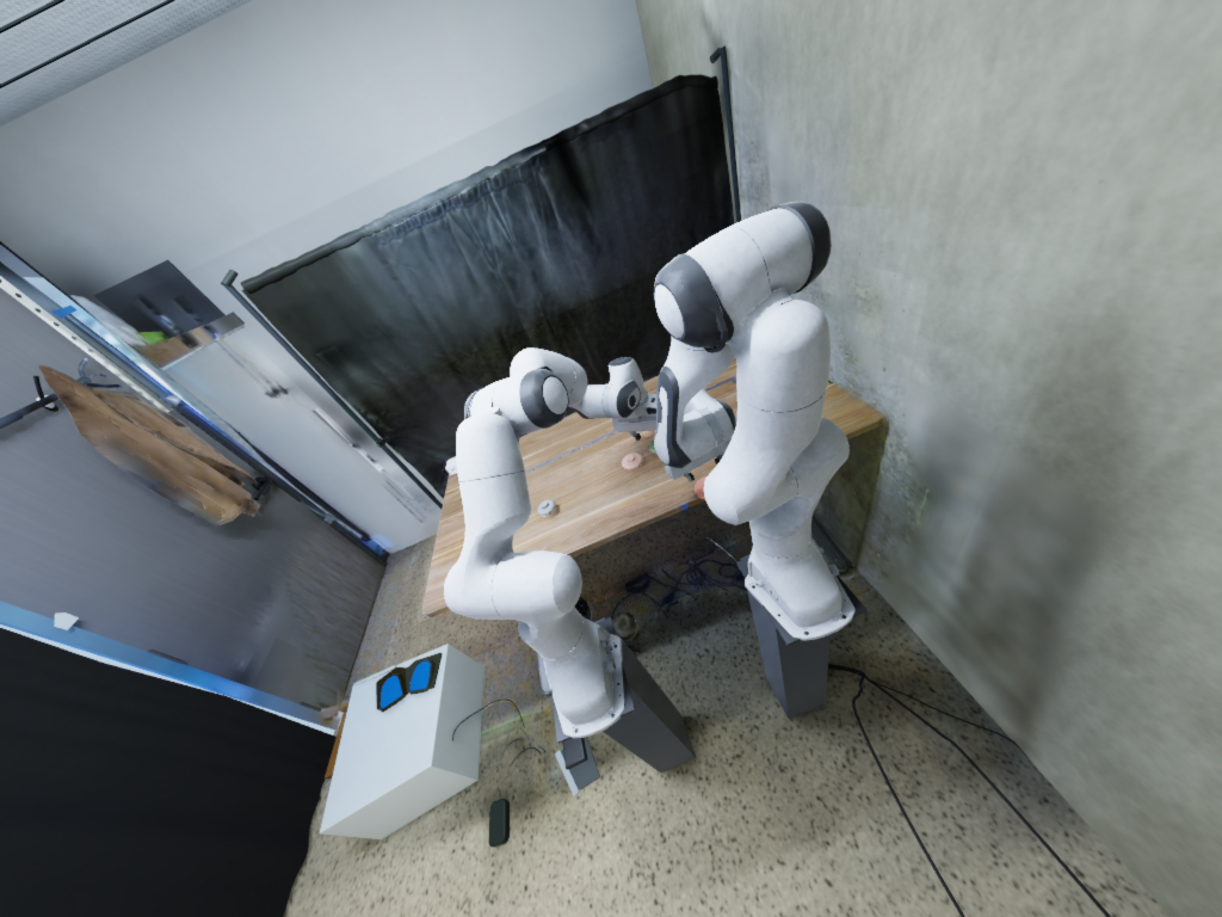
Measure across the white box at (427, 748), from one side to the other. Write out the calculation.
Physical span ≈ 57.9 cm
Edges: (343, 729), (479, 760)
Apparent span = sqrt((479 - 343)^2 + (760 - 729)^2) = 139 px
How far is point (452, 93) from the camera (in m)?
1.500
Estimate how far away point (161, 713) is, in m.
1.331
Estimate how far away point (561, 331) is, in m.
1.428
